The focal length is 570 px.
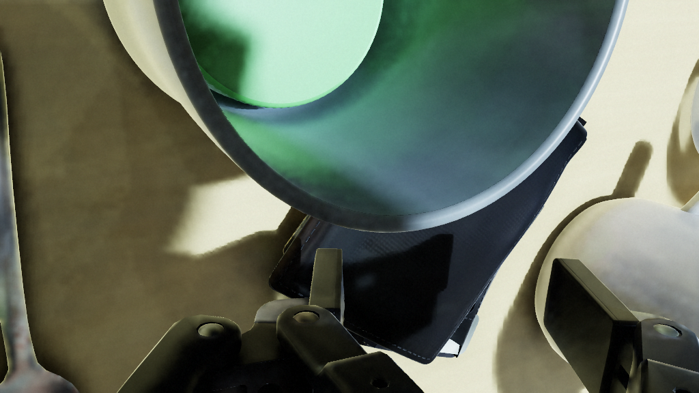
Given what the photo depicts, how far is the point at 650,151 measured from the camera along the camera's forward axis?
0.273 meters

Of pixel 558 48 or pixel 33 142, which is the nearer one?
pixel 558 48

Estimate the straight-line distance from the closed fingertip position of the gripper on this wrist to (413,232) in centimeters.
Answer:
2.8

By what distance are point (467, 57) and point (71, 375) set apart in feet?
0.474

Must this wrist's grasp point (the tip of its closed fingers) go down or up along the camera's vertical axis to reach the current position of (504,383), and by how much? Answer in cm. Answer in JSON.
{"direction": "down", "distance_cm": 6.5}

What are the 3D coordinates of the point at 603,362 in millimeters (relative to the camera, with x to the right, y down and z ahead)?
(58, 38, 130)

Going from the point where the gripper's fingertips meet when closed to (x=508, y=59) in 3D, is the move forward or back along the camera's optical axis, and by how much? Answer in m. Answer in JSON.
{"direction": "back", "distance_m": 0.042}

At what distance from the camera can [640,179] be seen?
276mm

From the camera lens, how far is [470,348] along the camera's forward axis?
25.4 centimetres

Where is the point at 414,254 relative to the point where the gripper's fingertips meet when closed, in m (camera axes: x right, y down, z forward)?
(-0.005, -0.004, 0.027)

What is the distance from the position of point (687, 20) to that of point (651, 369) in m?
0.217

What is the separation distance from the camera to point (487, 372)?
26.4 cm

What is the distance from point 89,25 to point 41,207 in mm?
49

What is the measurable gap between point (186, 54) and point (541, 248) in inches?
8.51

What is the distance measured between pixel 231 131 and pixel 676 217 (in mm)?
213

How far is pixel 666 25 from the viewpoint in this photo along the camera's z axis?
0.250 m

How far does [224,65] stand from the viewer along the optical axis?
0.454 feet

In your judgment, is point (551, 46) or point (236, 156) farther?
point (551, 46)

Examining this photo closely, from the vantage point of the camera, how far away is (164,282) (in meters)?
0.176

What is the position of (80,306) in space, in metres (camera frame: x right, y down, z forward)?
(-0.078, 0.032, 0.165)

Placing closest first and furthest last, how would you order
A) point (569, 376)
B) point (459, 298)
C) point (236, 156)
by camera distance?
point (236, 156), point (459, 298), point (569, 376)

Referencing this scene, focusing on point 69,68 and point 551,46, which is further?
point 69,68

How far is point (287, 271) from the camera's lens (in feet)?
0.588

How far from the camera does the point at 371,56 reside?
16.7cm

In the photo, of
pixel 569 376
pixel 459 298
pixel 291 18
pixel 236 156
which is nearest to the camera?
pixel 236 156

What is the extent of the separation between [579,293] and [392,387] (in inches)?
3.00

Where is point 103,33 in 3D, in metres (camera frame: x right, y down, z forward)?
(-0.063, -0.042, 0.147)
